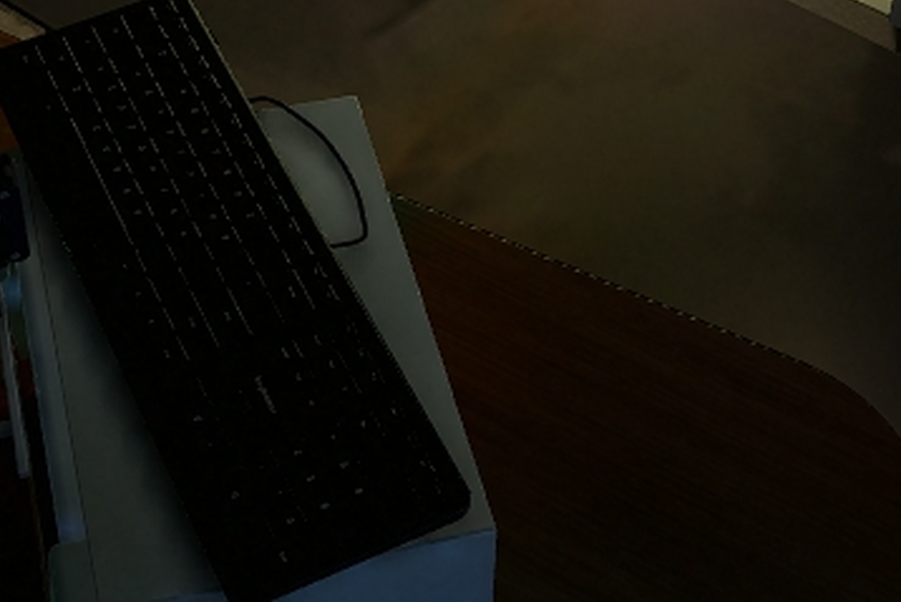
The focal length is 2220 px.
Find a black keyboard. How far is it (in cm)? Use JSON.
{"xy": [179, 220], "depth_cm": 131.3}
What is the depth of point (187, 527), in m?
1.183
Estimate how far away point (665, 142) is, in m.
2.806
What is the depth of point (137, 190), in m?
1.328
